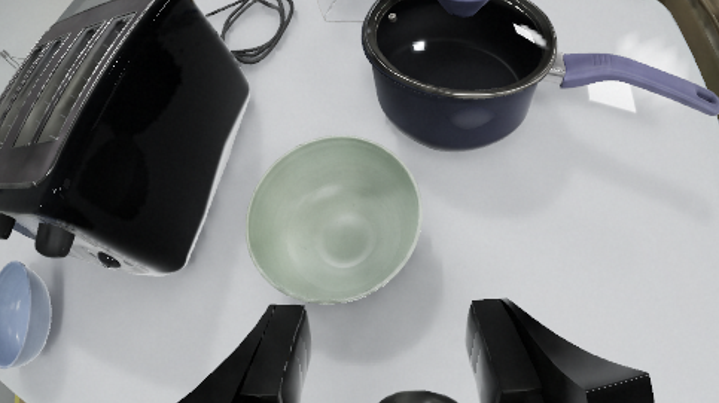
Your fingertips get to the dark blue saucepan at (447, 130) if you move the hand 0.051m to the right, 0.051m up and 0.205m forward.
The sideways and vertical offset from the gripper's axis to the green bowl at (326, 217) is 0.050m to the left and 0.025m down.
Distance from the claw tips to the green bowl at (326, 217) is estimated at 0.204m.
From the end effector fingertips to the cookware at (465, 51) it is 0.217m.
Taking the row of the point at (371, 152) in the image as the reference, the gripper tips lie below it.
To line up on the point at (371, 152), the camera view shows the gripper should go up.
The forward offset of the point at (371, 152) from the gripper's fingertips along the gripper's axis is 0.188m.
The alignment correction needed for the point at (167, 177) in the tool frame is 0.175m to the left and 0.023m up.
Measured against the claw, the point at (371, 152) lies left.
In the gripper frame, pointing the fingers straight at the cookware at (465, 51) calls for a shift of 0.058m to the right and 0.114m up.
